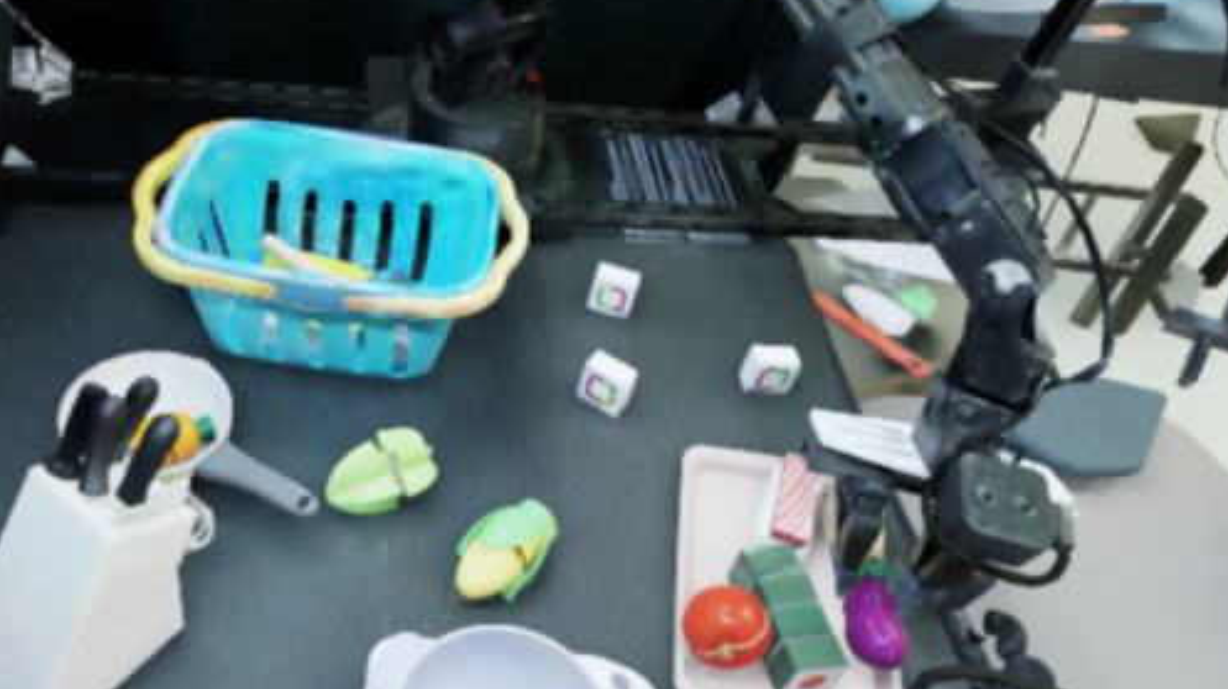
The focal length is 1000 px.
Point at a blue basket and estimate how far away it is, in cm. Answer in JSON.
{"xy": [245, 164], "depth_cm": 82.0}
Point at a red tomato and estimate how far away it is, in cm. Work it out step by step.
Pixel: (705, 633)
Edges: (693, 649), (749, 592)
Span in the image = sqrt((749 - 693)^2 + (649 - 592)^2) = 80 px
Real span: about 5.0 cm
Depth = focal length * real span / span in the image = 1000 * 5.0 / 80 = 62.5 cm
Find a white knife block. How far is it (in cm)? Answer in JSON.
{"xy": [43, 630], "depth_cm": 53.8}
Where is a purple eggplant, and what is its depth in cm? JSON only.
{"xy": [863, 638], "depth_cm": 61.8}
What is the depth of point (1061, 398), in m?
1.140
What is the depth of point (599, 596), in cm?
68.5
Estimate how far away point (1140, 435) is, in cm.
111.4
